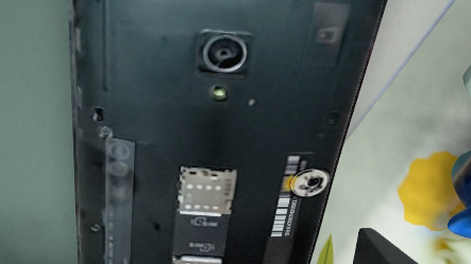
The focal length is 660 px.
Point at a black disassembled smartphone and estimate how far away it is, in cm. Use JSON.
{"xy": [264, 42], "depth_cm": 15.1}
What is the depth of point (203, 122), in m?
0.165
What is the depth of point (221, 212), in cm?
18.5
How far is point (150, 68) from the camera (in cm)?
15.6
